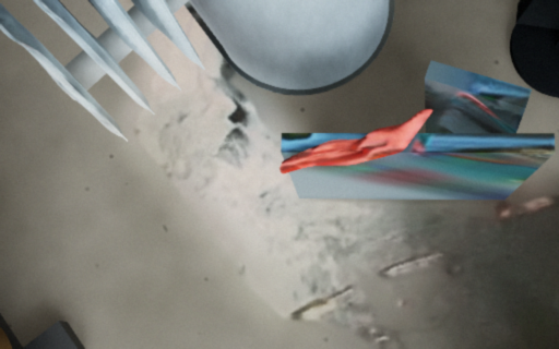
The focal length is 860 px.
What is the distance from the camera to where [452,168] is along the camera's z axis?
1.31 m

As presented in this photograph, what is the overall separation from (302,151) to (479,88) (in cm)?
26.3

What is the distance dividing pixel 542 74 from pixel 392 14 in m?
0.33

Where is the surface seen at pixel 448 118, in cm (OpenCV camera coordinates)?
(27.0, -9.0, 136.9)

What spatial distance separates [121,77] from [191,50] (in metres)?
0.12

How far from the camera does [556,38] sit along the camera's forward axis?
1.62 meters

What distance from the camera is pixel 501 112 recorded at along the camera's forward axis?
1.24 meters

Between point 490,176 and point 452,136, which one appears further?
point 490,176

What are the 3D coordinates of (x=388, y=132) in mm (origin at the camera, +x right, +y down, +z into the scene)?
(153, -59, 1202)

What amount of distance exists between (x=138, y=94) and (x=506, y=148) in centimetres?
51.5

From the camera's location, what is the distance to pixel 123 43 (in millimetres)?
1240

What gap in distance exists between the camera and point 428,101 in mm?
1322

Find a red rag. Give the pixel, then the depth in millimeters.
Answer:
(359, 148), 1202 millimeters

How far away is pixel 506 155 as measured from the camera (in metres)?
1.21

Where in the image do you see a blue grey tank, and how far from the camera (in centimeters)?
[285, 46], 128.9 centimeters

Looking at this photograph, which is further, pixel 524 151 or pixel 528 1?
pixel 528 1

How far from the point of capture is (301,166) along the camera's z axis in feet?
3.96

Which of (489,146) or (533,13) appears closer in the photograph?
(489,146)

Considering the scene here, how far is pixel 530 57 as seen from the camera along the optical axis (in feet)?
5.32
